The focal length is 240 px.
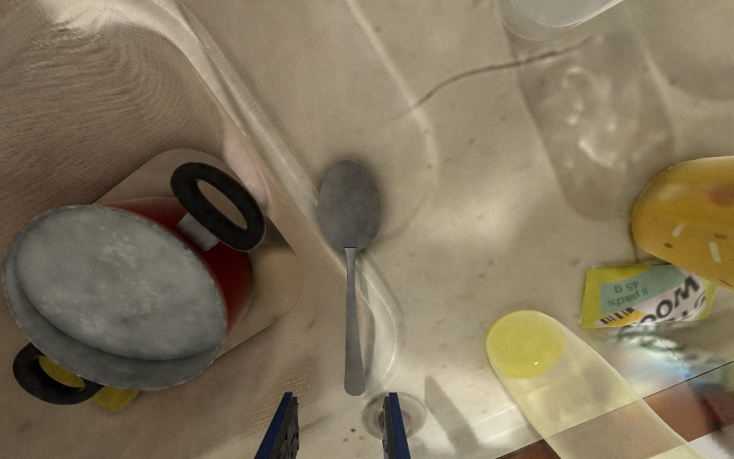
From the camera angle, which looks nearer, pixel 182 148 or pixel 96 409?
pixel 182 148

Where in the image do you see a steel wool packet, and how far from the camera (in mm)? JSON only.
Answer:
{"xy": [689, 297], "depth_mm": 173}

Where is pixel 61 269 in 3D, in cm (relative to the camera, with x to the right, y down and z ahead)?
(-26.9, 3.5, 21.5)

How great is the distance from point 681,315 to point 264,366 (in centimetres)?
36.8

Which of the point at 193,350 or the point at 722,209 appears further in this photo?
the point at 193,350

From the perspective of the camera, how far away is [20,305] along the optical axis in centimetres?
21.9

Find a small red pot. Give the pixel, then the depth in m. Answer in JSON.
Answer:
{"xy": [147, 326], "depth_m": 0.250}

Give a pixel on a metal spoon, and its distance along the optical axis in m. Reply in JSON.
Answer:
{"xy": [354, 202], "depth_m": 0.160}

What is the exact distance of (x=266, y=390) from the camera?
0.819ft

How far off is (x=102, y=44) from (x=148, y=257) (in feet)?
0.519

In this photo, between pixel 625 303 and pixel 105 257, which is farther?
pixel 105 257

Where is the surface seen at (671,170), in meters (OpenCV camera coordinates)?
(0.192, -0.037, 0.154)

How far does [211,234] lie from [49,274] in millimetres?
152

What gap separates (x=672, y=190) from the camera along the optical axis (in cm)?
14.5

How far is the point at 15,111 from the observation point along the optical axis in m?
0.164

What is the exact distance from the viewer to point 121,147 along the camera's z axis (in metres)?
0.228

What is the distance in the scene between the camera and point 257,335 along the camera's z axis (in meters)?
0.305

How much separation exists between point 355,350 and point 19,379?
34.6 cm

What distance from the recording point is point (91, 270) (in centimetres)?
21.8

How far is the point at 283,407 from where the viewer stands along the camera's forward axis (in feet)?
0.332

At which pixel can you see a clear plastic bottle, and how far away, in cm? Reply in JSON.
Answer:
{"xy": [599, 417], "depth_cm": 11.5}
